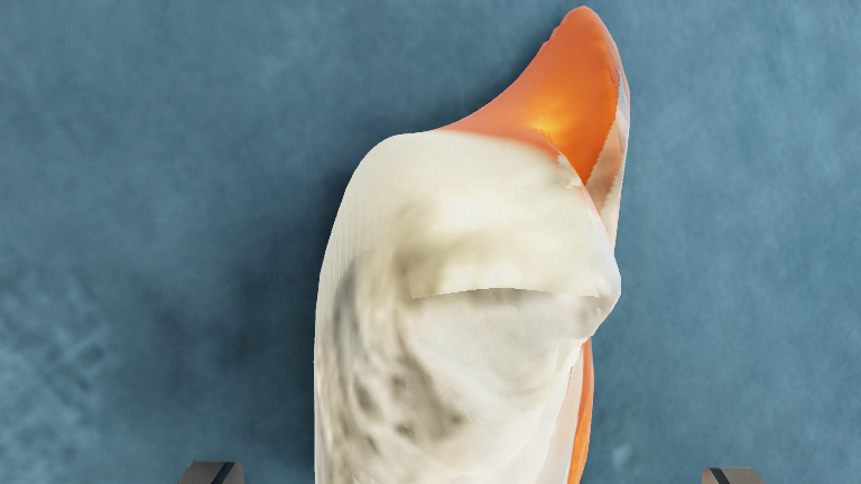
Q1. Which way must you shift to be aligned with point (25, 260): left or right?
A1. Left

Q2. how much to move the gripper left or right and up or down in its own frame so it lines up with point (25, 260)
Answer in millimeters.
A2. Left: 74mm, up: 39mm

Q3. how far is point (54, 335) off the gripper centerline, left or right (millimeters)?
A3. Left: 70mm

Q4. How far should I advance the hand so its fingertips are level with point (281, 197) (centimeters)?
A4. 2.9cm

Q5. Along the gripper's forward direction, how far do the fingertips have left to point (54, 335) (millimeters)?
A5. 11mm

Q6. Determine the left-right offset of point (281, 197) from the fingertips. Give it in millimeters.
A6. Left: 35mm

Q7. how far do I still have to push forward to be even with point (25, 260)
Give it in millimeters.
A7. 9mm

